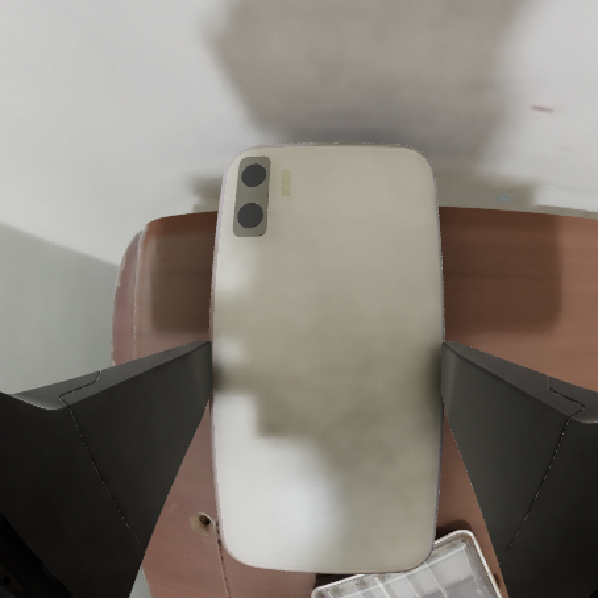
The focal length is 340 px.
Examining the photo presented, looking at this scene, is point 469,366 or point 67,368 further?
point 67,368

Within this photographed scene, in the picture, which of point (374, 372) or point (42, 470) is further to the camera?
point (374, 372)

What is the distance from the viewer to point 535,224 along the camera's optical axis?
0.450 ft

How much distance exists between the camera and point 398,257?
87mm

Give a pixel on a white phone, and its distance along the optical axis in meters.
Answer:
[307, 368], 0.087 meters

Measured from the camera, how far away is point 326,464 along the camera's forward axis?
0.08 meters

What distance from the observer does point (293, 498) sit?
0.08 m

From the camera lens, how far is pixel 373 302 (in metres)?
0.09

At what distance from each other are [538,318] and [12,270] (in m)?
0.41

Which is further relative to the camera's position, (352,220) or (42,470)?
(352,220)

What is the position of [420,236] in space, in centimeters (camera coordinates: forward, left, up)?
(8.7, -3.3, 1.7)

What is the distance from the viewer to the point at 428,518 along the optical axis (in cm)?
7.7

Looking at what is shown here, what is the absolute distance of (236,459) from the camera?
3.40 inches

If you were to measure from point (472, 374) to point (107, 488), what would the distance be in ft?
0.24

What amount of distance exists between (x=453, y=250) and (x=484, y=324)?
1.44 inches

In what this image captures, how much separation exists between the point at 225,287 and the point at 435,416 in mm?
66

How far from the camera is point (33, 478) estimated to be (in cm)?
3.3

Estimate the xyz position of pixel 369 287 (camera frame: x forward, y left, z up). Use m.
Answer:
(0.087, -0.018, 0.003)
